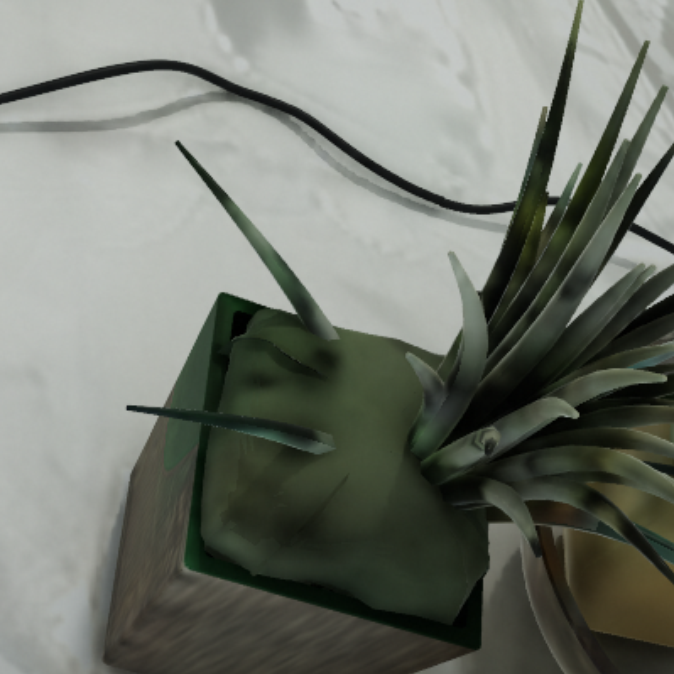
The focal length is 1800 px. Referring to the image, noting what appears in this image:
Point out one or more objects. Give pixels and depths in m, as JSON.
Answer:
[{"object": "green plant", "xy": [276, 502], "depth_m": 0.735}]

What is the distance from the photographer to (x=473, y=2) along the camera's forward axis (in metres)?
1.224

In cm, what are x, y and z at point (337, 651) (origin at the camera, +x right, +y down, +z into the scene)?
(0.0, 14.0, 80.3)

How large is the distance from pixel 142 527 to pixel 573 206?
0.866 ft

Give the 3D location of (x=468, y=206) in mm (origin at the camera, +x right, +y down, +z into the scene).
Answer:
(81, -80, 1113)

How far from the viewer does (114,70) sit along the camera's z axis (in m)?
1.008

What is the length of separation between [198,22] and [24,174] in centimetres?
17.7

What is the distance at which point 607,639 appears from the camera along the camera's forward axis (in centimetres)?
96.0

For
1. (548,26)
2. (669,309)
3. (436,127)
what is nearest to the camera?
(669,309)

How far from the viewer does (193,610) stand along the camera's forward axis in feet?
2.555

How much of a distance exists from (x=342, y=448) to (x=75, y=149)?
33.4 centimetres

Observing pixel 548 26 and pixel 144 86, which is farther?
pixel 548 26

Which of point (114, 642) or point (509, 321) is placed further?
point (114, 642)

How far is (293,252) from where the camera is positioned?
104.5cm

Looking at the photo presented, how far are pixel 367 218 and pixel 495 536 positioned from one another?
0.686 ft

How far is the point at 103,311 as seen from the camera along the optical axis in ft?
3.165

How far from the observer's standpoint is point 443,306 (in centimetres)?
107.7

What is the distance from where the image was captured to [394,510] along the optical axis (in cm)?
75.4
